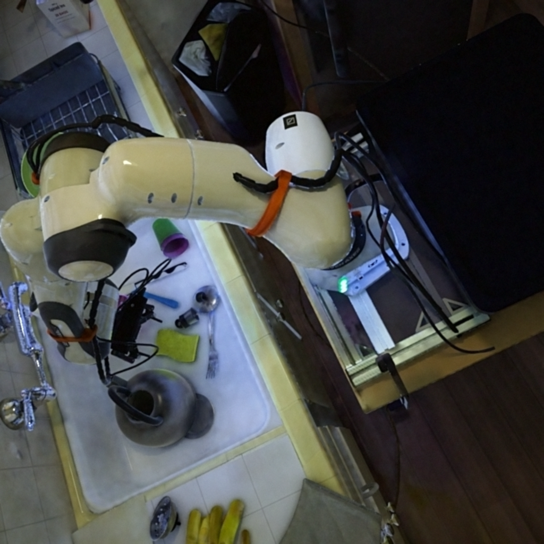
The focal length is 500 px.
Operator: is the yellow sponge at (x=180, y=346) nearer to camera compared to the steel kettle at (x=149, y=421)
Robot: Nope.
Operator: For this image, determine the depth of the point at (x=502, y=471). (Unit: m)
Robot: From the viewpoint of this photo, the point at (x=502, y=471) is 1.72 m away.
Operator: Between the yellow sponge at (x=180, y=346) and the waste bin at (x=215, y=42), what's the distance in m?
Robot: The straight-line distance between the yellow sponge at (x=180, y=346) and the waste bin at (x=215, y=42) is 1.22 m.
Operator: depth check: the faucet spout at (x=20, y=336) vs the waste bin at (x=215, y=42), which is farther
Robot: Checking the faucet spout at (x=20, y=336) against the waste bin at (x=215, y=42), the farther from the camera turns out to be the waste bin.
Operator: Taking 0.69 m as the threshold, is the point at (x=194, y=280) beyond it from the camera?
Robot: Yep.
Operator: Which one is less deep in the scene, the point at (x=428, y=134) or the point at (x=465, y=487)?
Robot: Depth-wise, of the point at (x=428, y=134) and the point at (x=465, y=487), the nearer is the point at (x=428, y=134).
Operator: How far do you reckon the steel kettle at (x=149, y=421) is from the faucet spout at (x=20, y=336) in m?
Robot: The faucet spout at (x=20, y=336) lies at a distance from the steel kettle at (x=149, y=421) of about 0.33 m.
